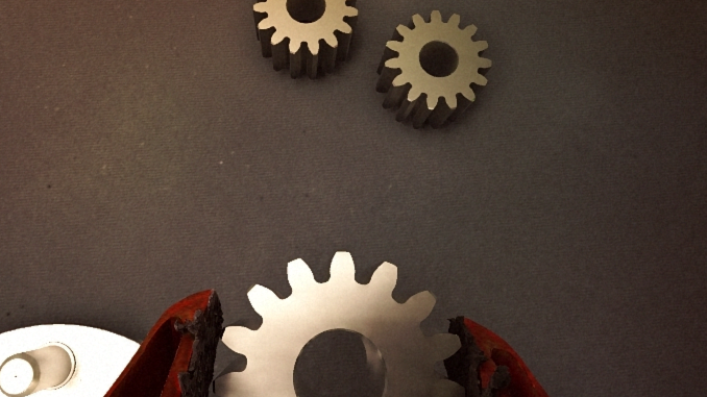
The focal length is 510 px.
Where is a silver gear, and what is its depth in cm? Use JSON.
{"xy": [264, 371], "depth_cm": 8.5}
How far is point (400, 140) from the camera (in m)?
0.219
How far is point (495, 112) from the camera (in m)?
0.223
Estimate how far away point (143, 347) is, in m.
0.077
